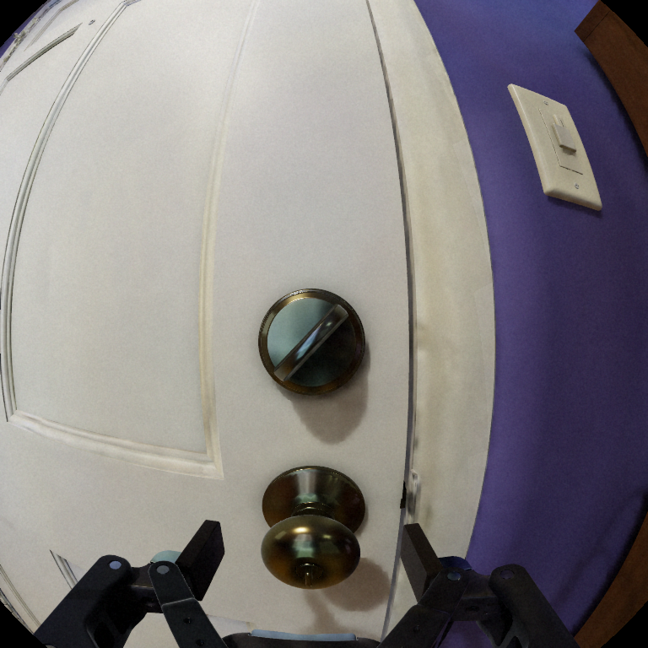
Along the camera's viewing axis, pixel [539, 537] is 16.8 cm out.
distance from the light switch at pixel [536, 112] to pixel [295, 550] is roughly 37.1 cm
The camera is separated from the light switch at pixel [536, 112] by 16.8 cm.
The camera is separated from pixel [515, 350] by 17.2 cm.
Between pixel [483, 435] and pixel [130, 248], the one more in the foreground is pixel [483, 435].
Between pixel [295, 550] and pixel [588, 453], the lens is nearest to pixel [295, 550].
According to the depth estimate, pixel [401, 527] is 18.1 cm from the camera.
